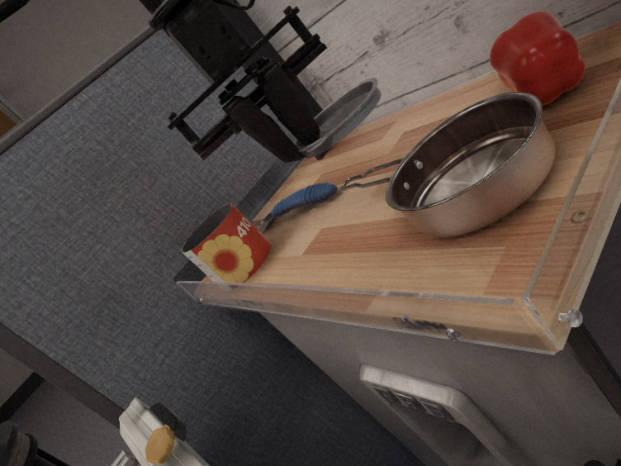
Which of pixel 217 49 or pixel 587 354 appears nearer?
pixel 587 354

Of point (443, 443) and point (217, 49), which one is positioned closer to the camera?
point (217, 49)

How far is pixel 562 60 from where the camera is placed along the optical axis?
0.27 meters

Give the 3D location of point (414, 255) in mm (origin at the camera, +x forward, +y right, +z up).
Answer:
(270, 61, -13)

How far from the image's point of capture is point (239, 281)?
0.42m

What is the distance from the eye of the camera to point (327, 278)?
0.32 metres

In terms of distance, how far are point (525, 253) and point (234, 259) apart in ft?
0.86

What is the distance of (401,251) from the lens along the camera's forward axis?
283 mm

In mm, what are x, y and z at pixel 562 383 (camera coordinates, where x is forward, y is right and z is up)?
(237, 129, -77)

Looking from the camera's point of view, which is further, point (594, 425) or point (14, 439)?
point (594, 425)

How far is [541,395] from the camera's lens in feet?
0.85

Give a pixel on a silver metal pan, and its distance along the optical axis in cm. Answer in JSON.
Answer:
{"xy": [480, 140], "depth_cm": 30.5}

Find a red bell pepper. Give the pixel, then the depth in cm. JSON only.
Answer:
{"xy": [523, 51], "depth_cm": 27.7}

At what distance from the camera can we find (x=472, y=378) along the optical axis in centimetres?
29.6

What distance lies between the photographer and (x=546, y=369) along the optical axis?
235 mm

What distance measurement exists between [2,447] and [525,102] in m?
0.31

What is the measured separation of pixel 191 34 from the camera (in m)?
0.24

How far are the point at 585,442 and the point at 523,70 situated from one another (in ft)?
0.73

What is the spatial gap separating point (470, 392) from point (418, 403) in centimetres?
5.9

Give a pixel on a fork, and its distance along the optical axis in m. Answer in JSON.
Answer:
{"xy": [320, 195], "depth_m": 0.423}
